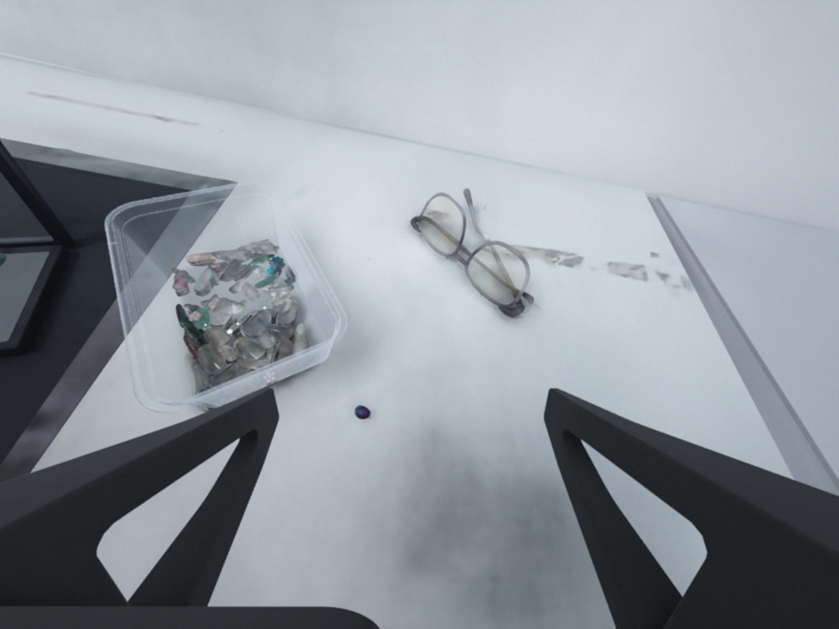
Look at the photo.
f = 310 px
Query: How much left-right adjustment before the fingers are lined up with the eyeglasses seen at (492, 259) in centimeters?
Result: Right: 6.7 cm
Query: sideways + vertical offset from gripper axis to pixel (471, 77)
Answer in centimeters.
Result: Right: 6.3 cm / up: 18.7 cm
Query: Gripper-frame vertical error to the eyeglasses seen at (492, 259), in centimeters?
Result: Up: 1.2 cm
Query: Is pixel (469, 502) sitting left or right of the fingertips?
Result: Right
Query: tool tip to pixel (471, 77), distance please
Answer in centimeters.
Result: Roughly 39.9 cm
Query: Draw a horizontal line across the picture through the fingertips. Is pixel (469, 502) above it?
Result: No
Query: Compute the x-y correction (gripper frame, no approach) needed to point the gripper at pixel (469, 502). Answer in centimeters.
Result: Right: 3.5 cm / down: 11.3 cm
